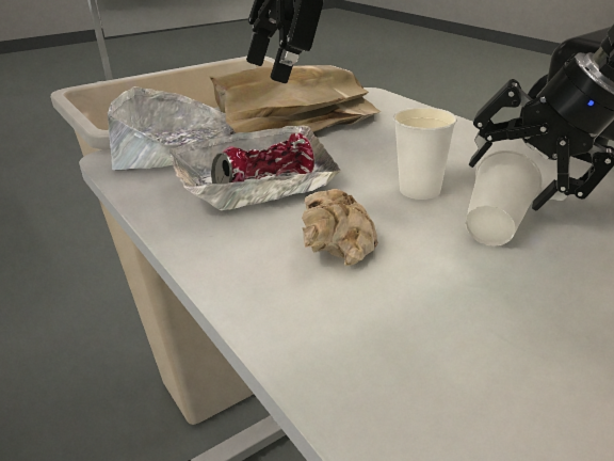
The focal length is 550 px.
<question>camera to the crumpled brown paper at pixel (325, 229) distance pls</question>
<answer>~0.570 m</answer>
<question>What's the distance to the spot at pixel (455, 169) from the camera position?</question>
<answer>~0.788 m</answer>
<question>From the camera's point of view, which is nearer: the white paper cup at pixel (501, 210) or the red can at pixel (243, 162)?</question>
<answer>the white paper cup</answer>
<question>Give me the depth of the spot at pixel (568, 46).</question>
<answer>~0.767 m</answer>
